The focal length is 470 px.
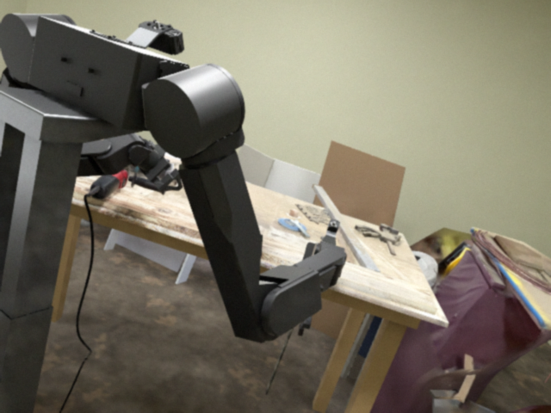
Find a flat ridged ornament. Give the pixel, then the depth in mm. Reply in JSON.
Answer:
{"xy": [318, 216], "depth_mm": 1910}

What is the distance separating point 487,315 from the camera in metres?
1.853

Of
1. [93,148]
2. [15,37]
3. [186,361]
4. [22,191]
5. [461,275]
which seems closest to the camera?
[22,191]

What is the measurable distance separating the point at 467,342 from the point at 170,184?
1.331m

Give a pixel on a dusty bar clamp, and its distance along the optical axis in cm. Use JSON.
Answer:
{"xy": [388, 233], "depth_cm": 192.1}

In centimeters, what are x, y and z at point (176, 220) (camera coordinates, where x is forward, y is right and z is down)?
(135.3, -28.4, 4.1)

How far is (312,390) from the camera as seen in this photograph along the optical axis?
2.368 metres

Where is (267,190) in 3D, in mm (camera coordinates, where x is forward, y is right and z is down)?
(2070, -36, -70)

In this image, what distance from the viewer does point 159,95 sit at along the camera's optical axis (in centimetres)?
67.8

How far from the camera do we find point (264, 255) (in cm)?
132.5

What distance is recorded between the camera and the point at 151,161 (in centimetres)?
114.7

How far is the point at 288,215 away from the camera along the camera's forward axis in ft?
5.944

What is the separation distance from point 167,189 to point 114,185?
24.7cm

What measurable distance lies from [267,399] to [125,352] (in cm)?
70.3

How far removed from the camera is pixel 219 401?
2092 millimetres

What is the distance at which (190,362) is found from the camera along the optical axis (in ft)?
7.485

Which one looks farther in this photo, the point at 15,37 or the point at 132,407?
the point at 132,407

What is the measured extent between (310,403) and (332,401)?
0.449 feet

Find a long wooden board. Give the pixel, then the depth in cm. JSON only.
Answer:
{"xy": [398, 295], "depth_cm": 132.5}

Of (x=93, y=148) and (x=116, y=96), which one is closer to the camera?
(x=116, y=96)
